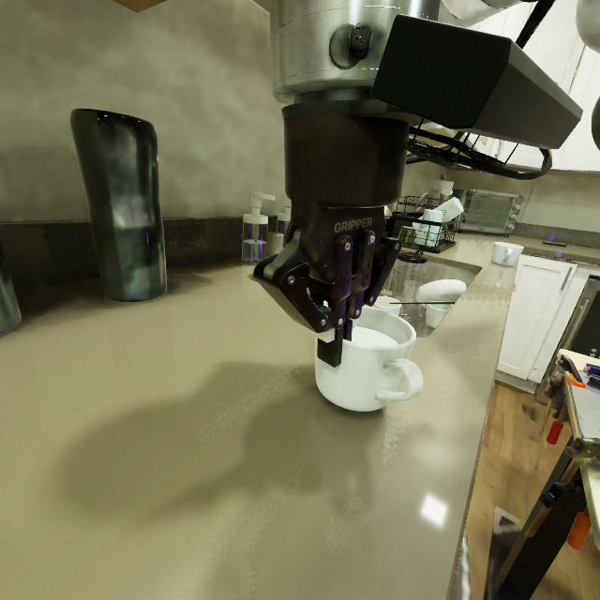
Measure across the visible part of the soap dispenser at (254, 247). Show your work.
Actual size ≈ 9.6 cm
Edges: (254, 264), (255, 224)
Apparent size = √((255 - 254)² + (264 - 224)²) = 40 px
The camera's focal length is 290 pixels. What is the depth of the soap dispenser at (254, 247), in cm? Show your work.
Distance = focal length · actual size / apparent size = 290 · 9.6 / 40 = 69.6 cm
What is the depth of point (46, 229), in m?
0.460
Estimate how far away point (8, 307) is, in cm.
34.1
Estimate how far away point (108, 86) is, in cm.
49.1
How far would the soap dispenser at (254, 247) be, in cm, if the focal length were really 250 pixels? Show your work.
Distance = focal length · actual size / apparent size = 250 · 9.6 / 40 = 60.0 cm
